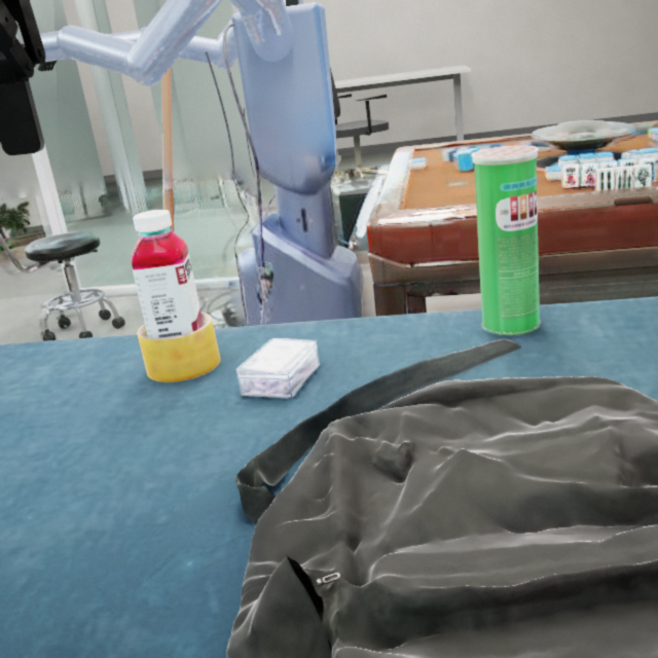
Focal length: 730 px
<question>Which is at less depth: the yellow tape roll near (x=165, y=363) or the point at (x=607, y=545)?</question>
<answer>the point at (x=607, y=545)</answer>
<question>What depth does the camera see the green chip can near (x=502, y=252) at?</question>
<answer>80.6 centimeters</answer>
<question>Determine whether the red bottle near (x=173, y=305) is located at a distance greater than 100 centimeters from the camera.</question>
<answer>no</answer>
